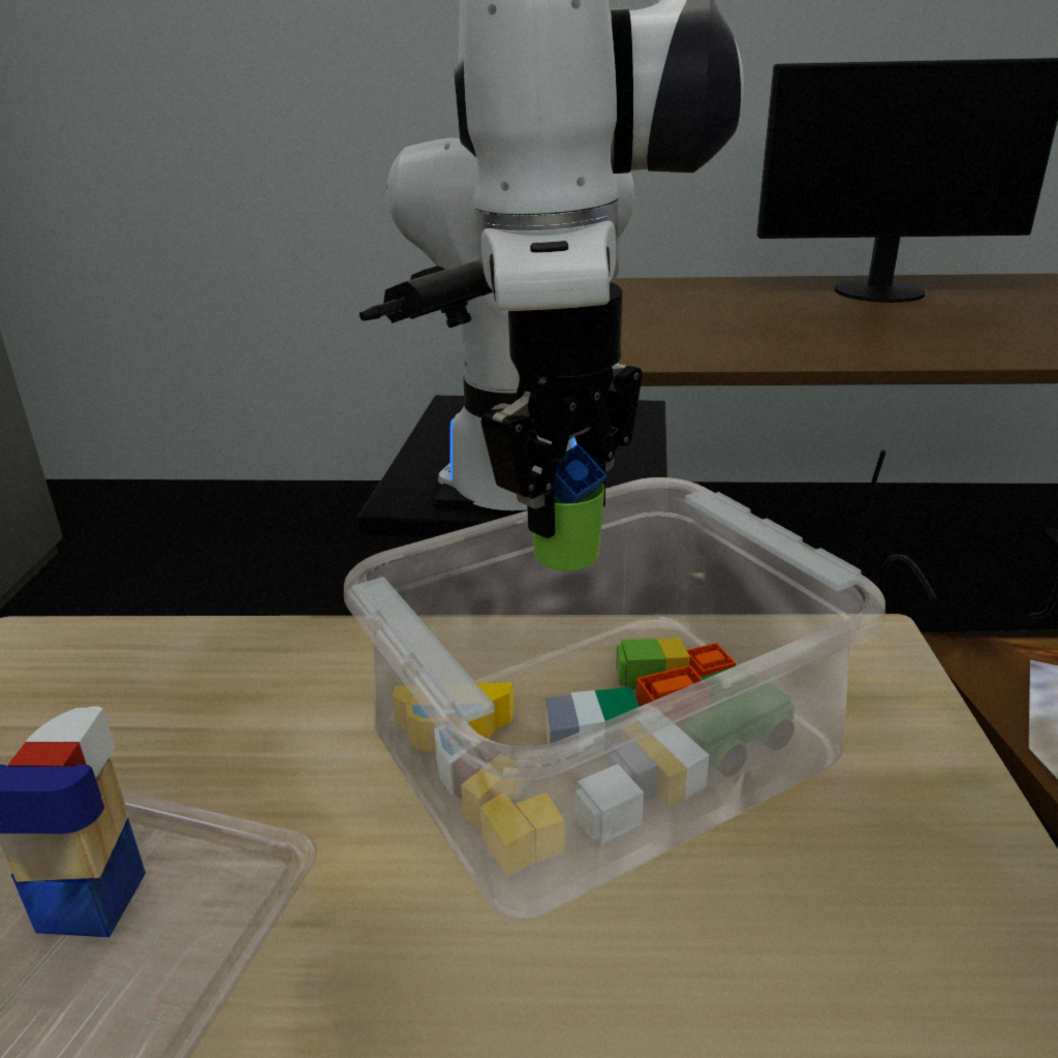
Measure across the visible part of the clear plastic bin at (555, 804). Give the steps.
Actual span ≈ 34.7 cm
Edge pixels: (398, 766), (819, 548)
Apparent span = √((819 − 398)² + (766 − 548)²) = 474 px
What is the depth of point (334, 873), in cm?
59.8
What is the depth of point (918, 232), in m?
1.99
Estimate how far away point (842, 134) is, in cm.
189.8
